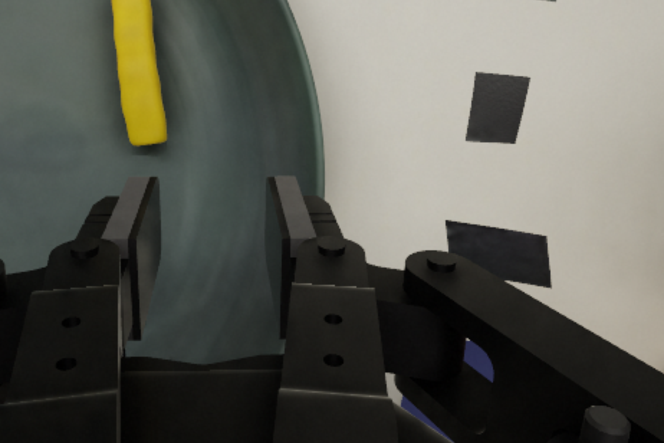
Relative to the gripper, is the point at <95, 43> on the left? Write 1 for yes and 0 for no. Answer: 1
To center the gripper on the point at <582, 196>, go left or right? Use a full sentence. Answer: Measured against the claw, the point at <582, 196> lies right.
If the hand keeps moving straight where it points, how far until the fingertips are level with the point at <95, 43>? Use a full sentence. Answer: The gripper's remaining advance to be level with the point at <95, 43> is 0.079 m.
